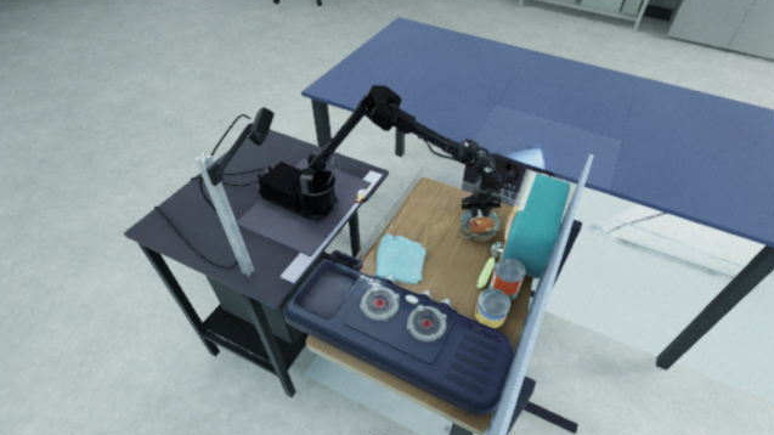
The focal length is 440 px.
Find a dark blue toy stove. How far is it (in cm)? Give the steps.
Pixel: (354, 320)
Endpoints: (305, 280), (506, 380)
Size in pixels = √((506 - 305)² + (380 - 280)²) = 225 px
Actual size ≈ 47.8 cm
Distance = focal length · actual size / size in pixels = 440 · 47.8 / 225 = 93.5 cm
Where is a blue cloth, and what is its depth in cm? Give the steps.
Pixel: (389, 261)
Endpoints: (376, 255), (423, 262)
Size in pixels = √((423 - 376)² + (262 - 255)²) = 48 px
Actual size ≈ 11.6 cm
Distance = focal length · actual size / size in pixels = 440 · 11.6 / 48 = 106.3 cm
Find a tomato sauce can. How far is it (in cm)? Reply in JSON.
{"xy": [506, 275], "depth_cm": 95.9}
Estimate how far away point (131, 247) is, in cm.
191.0
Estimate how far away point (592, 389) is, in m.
1.567
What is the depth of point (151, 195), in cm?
213.3
